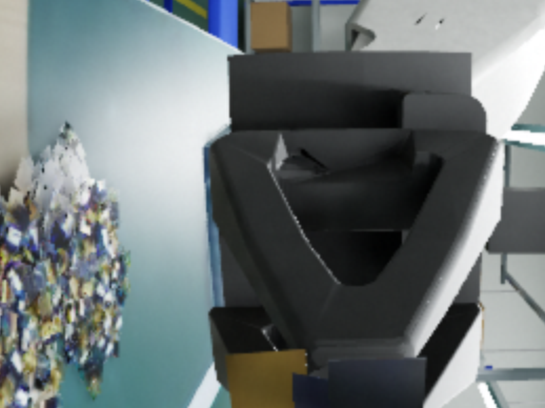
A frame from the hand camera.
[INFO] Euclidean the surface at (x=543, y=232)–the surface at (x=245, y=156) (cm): 10.1
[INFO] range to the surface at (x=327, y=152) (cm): 14.1
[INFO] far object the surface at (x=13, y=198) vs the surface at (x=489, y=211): surface at (x=13, y=198)
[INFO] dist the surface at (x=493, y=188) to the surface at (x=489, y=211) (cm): 0.6
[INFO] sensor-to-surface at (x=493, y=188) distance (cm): 12.5
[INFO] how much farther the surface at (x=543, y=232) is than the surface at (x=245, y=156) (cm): 4.5
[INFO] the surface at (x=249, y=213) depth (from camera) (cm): 11.4
